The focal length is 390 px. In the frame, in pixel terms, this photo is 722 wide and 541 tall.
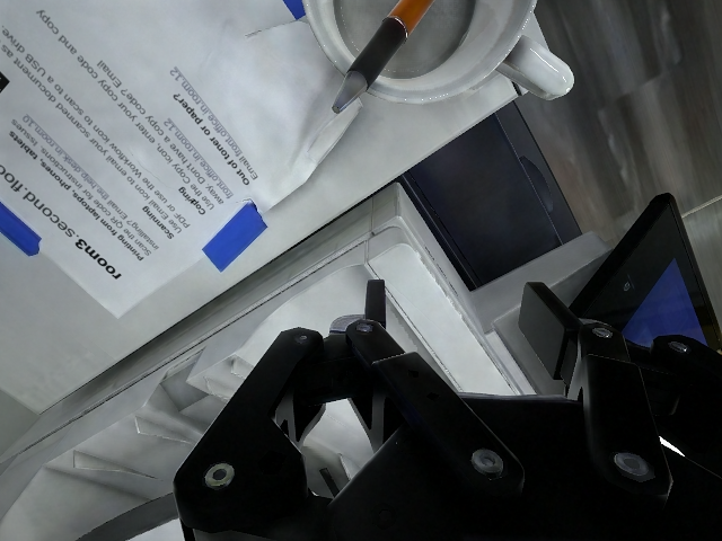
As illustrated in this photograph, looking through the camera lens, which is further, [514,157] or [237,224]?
[514,157]

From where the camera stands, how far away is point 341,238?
1.026 ft

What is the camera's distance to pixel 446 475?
7.3 centimetres

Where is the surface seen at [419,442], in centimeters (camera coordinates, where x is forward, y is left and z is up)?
(8.2, -1.2, -3.6)

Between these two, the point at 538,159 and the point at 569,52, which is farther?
the point at 569,52

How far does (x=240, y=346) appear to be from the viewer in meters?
0.272

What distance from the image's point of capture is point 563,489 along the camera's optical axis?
7.2cm

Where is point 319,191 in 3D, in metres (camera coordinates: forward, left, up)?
(0.284, 0.030, 0.057)

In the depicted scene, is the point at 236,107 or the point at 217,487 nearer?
the point at 217,487

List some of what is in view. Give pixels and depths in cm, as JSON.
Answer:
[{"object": "writing instrument", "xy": [377, 54], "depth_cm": 15.6}]

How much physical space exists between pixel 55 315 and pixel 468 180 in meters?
0.423

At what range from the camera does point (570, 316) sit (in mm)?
134

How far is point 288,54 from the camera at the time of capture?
239mm

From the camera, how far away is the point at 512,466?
2.74 inches

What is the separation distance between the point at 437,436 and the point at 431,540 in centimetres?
1.7

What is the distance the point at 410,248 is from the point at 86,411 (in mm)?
364

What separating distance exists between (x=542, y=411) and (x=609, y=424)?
0.015m

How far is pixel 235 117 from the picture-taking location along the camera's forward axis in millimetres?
260
